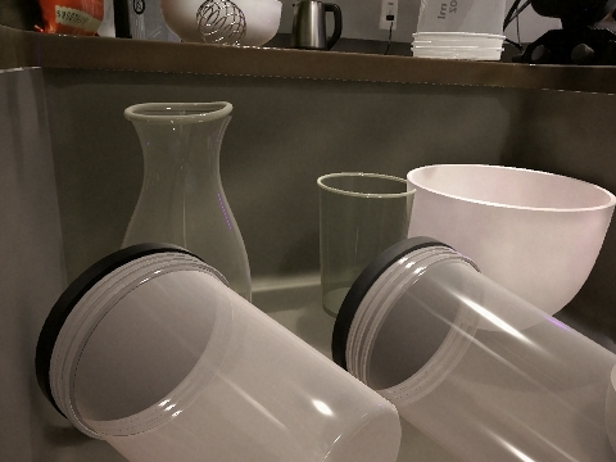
So how much further back is the kettle near (316, 31) than pixel (451, 87), then? Answer: Around 1270 millimeters deeper.
What is the distance between the camera and pixel (606, 145)? Answer: Pixel (606, 145) sits about 371 millimeters away.
Please determine how far apart the kettle near (316, 31) and pixel (513, 130) are. Answer: That's roughly 1380 millimeters.
Distance of pixel (122, 73) from the lens? Answer: It's roughly 345 millimeters from the lens.
